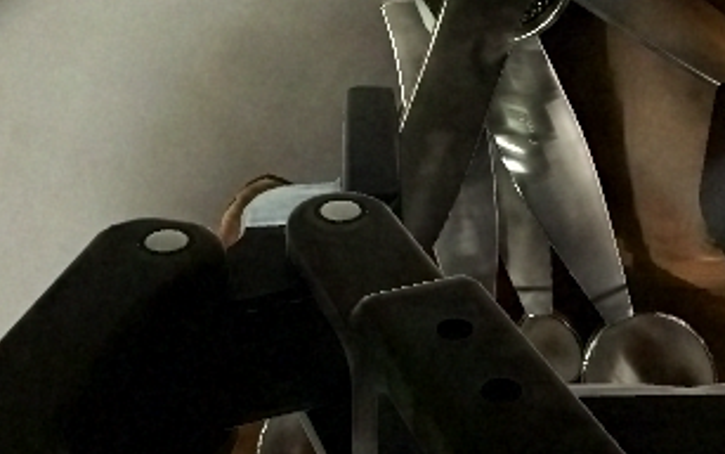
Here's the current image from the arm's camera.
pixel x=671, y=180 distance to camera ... 20.3 centimeters.
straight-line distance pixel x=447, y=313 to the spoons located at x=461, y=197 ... 10.9 centimeters.
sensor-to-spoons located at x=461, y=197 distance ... 20.5 centimeters.
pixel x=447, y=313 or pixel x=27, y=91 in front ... Pixel x=447, y=313.
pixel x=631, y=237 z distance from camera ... 21.9 centimeters.
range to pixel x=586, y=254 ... 21.0 centimeters.
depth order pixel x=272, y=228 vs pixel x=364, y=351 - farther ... Pixel x=272, y=228.
